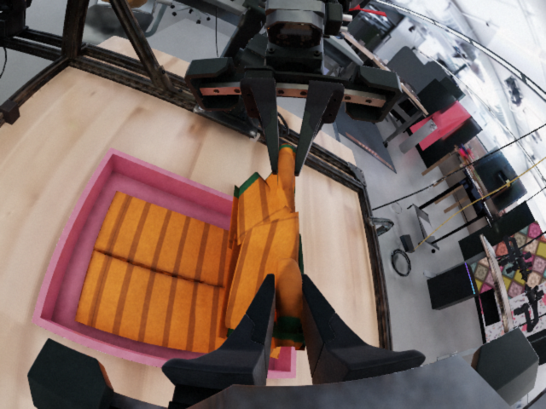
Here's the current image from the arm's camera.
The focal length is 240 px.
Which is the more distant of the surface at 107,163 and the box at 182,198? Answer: The box at 182,198.
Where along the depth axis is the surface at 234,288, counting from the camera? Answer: 166 mm.
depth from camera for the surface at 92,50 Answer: 321 mm.
